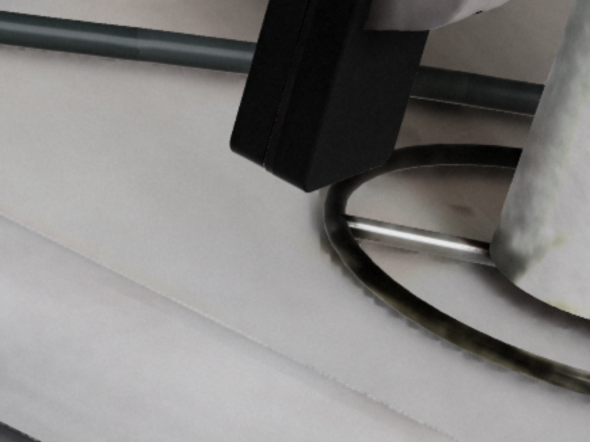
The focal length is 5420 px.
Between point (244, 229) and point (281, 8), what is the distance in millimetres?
497

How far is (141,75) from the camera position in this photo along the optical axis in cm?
123.9

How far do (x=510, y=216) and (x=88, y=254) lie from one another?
9.6 cm

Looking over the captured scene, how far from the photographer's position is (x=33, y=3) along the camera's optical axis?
126.5cm

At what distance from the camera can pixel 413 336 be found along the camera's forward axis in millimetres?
1141

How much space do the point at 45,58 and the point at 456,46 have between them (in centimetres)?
12.2

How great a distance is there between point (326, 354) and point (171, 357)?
6.5cm

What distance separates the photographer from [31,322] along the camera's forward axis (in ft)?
3.516

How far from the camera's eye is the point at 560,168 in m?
1.155

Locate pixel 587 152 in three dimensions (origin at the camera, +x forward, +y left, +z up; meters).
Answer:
(1.150, -0.062, 0.015)

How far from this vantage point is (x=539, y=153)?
3.810 ft

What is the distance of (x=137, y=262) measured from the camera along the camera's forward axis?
114.0 centimetres

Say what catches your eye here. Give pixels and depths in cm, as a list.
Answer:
- grey cord (213,56): 124.6 cm

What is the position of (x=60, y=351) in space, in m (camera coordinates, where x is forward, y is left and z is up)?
(1.067, 0.046, -0.026)

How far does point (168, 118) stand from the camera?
3.998ft
